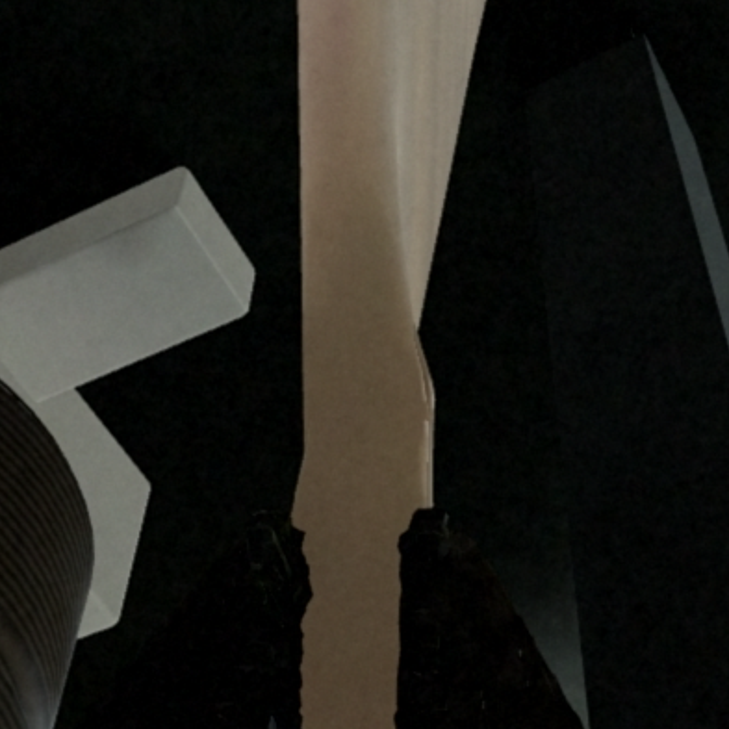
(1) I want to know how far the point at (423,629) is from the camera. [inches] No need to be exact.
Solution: about 3 in
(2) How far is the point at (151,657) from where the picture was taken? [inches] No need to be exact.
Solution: about 3 in
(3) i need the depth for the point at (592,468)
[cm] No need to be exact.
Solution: about 31 cm
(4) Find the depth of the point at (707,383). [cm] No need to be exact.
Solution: about 31 cm
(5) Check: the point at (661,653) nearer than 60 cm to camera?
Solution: yes
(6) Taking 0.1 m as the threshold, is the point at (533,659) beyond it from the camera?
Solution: no
